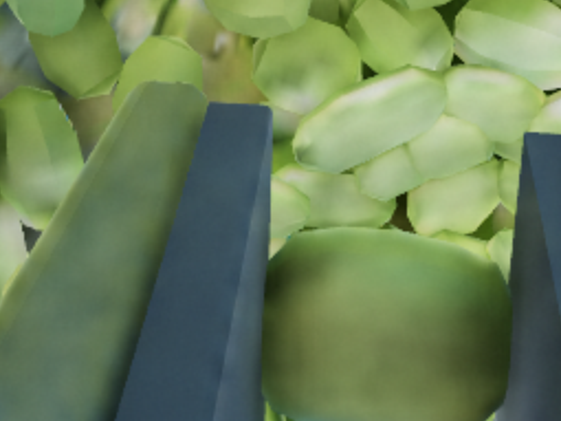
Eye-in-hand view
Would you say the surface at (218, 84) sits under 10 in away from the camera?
yes

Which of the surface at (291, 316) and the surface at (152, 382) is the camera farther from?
the surface at (291, 316)

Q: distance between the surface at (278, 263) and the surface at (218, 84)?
4.2 in

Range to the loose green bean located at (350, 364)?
2.9 in

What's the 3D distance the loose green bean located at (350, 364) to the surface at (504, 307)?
0.3 in

